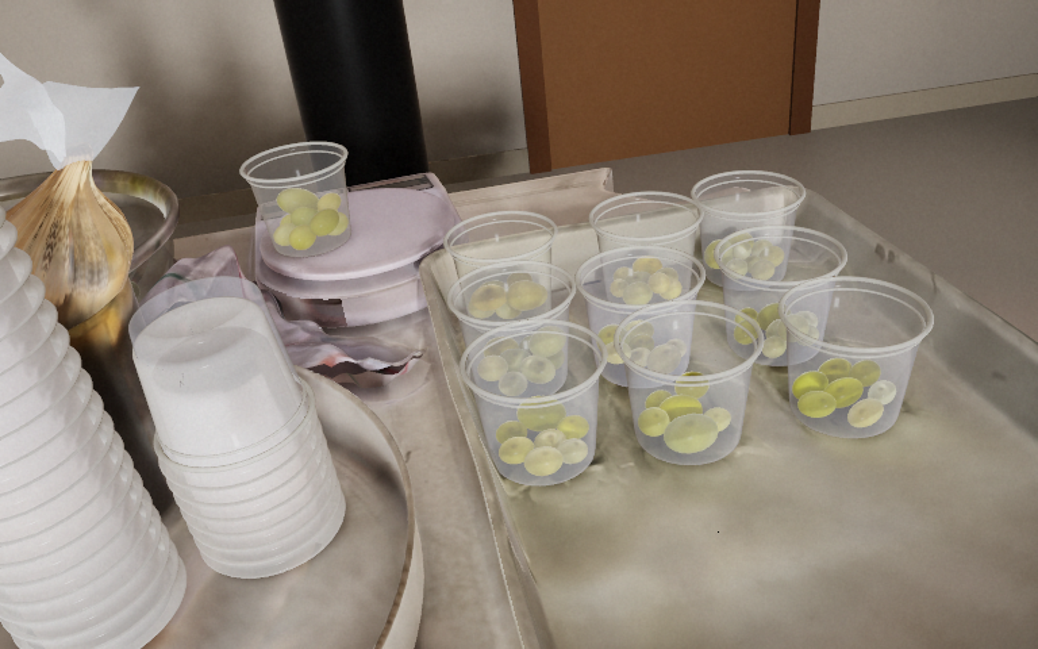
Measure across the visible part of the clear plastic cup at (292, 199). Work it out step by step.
Real size ≈ 6.2 cm
Endpoints: (257, 201), (347, 197)
Apparent size = √((347 - 257)² + (201 - 197)²) = 90 px
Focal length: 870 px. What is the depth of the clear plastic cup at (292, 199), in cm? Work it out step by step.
Depth = focal length · real size / apparent size = 870 · 6.2 / 90 = 59.9 cm
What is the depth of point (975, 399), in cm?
47.9
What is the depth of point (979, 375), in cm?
48.0
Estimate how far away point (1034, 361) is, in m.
0.449
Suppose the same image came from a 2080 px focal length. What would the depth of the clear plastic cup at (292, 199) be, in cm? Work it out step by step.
Depth = focal length · real size / apparent size = 2080 · 6.2 / 90 = 143.3 cm
